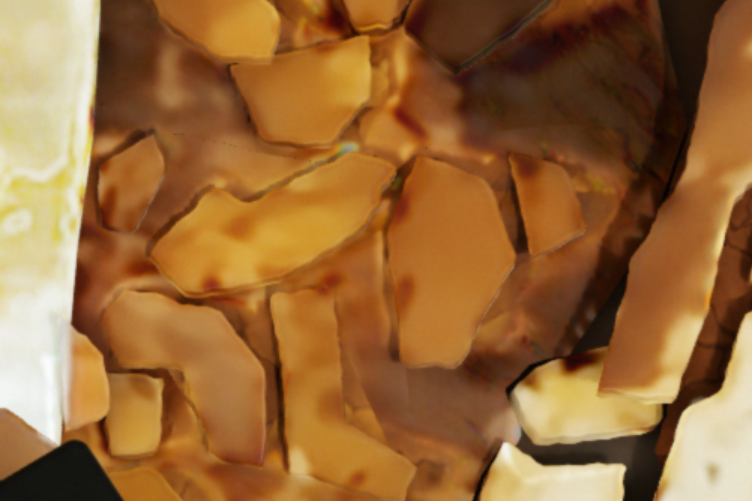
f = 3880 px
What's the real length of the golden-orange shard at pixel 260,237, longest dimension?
approx. 71 mm
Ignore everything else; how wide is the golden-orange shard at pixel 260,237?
approx. 26 mm
